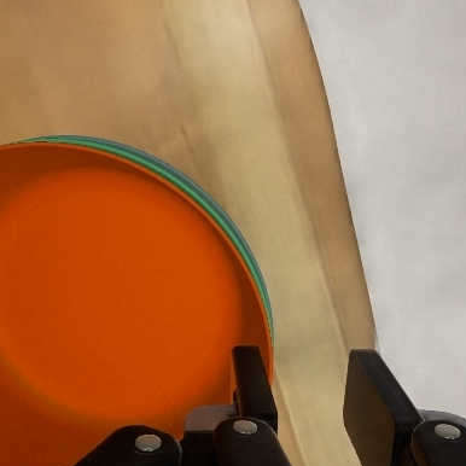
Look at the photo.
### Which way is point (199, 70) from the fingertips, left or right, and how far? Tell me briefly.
0.025 metres left to line up with point (199, 70).

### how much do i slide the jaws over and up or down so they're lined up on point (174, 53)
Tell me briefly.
Move the gripper 0.034 metres left and 0.083 metres up.

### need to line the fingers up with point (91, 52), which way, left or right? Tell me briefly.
Left, that's it.

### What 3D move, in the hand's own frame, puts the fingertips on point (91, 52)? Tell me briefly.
It's 0.063 metres left, 0.084 metres up and 0.083 metres forward.

